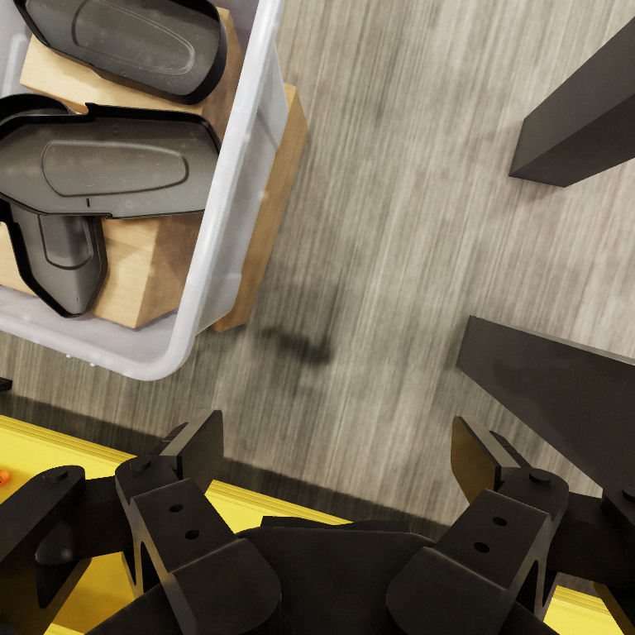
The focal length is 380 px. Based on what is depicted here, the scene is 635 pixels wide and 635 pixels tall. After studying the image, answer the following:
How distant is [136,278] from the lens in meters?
0.601

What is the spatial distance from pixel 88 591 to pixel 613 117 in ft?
4.776

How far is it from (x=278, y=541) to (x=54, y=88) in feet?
2.461

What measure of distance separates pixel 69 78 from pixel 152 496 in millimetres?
723

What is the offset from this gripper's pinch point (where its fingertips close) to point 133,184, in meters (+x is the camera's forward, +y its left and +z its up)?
(0.408, 0.277, 0.238)

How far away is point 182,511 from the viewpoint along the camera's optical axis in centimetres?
7.3

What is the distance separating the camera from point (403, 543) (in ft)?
0.240

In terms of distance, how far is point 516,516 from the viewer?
7.2 centimetres

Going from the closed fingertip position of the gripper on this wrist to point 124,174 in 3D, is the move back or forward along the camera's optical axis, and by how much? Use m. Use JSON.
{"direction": "forward", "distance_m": 0.404}

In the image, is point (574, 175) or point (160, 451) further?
point (574, 175)

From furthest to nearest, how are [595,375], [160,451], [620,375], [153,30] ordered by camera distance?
[153,30]
[595,375]
[620,375]
[160,451]

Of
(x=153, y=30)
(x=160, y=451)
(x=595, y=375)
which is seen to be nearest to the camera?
(x=160, y=451)

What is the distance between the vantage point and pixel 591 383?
0.476 meters

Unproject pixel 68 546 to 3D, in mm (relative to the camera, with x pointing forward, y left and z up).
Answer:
(91, 60, -55)

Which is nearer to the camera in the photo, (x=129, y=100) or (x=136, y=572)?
(x=136, y=572)

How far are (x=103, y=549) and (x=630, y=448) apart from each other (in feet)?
1.613

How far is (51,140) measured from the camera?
0.515 meters

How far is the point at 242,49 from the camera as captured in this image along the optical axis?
0.649 m

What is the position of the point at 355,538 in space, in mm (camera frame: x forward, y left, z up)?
(74, -8, -43)

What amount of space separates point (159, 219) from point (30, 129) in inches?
7.43

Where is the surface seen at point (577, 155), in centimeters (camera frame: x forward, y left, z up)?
(75.1, -51.6, 32.2)

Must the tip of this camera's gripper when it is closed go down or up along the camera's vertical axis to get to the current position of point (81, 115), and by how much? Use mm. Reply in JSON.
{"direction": "up", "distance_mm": 308}

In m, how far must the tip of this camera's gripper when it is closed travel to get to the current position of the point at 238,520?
0.856

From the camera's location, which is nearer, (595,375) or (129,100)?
(595,375)

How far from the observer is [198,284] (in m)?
0.507

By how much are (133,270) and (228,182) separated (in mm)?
232

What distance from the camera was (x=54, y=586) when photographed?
85 millimetres
